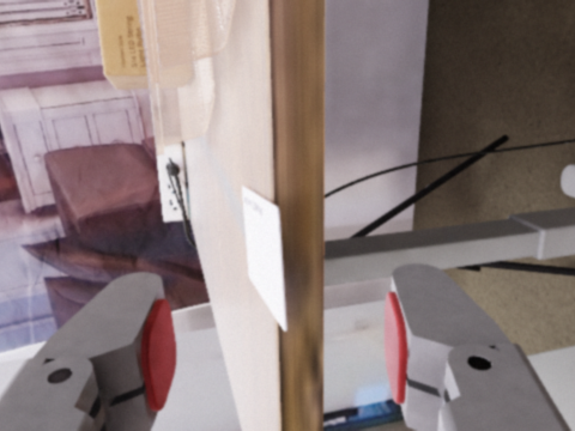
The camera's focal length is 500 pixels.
Is it the case that the spot at (228, 267) is closer to the camera than the white card seen at (261, 230)? Return JSON.
Answer: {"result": false}
the depth at the spot at (325, 298)? I need it in centimetres. Return JSON.
Answer: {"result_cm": 193.1}
Depth estimate for the spot at (490, 105), please. I need it in centimetres. Return JSON.
Answer: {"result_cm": 139.5}
Which is nearer in depth, the spot at (429, 218) or the spot at (480, 400)? Return JSON.
Answer: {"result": "spot at (480, 400)"}
How far apart, point to point, are the spot at (191, 272) and the white card seen at (261, 230)? I need it in centimetres. Return JSON.
Answer: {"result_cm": 79.1}
